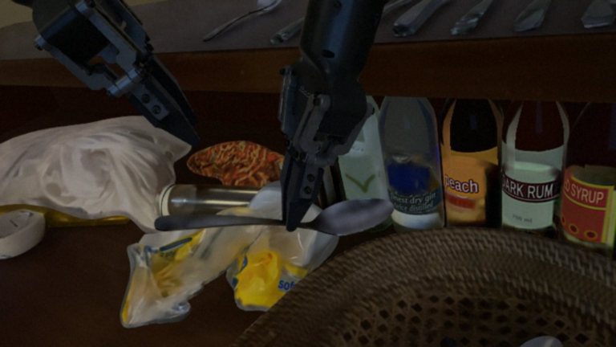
Input: How far away does the silver spoon near (353, 217) sit from the point where this was shot?
(a) 38.2 cm
(b) 18.3 cm
(c) 8.7 cm
Output: (a)
Input: i need the depth for the white cup near (30, 223)
(a) 53.0 cm
(b) 84.6 cm
Output: (b)
Input: How much distance separates the camera from pixel (533, 222)?
(a) 82.1 cm
(b) 54.4 cm
Output: (b)
Input: Camera-to-pixel (94, 3) range?
(a) 16.0 cm
(b) 24.8 cm
Output: (b)
Input: Which object lies further away from the lens, pixel (596, 153) or pixel (394, 104)?
(a) pixel (394, 104)
(b) pixel (596, 153)
Output: (a)
Input: Depth check: is pixel (127, 26) in front of pixel (495, 161) from the camera's point of view?
(a) Yes
(b) No
Output: (a)
Input: How long would a straight line from the silver spoon near (353, 217) to pixel (596, 153) be?
(a) 42.2 cm
(b) 27.2 cm
Output: (b)
Input: Tell me how far into the scene pixel (240, 161) sits, measured from the camera.
(a) 116.5 cm
(b) 81.8 cm
Output: (b)
